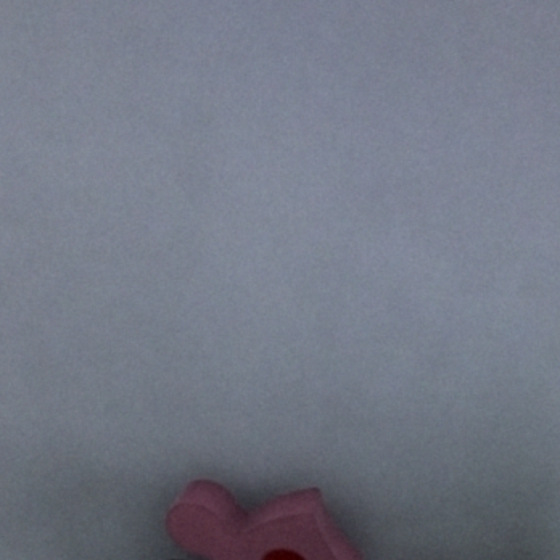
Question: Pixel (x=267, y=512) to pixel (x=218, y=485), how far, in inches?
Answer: 0.4 in.

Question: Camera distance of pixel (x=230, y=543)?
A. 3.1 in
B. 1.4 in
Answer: A

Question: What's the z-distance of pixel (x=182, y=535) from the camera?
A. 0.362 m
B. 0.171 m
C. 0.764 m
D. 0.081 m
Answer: D

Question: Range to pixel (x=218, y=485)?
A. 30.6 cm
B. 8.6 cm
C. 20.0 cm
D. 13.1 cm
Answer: B

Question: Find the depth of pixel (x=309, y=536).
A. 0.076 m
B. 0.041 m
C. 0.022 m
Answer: A

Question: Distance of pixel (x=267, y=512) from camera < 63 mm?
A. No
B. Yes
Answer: A

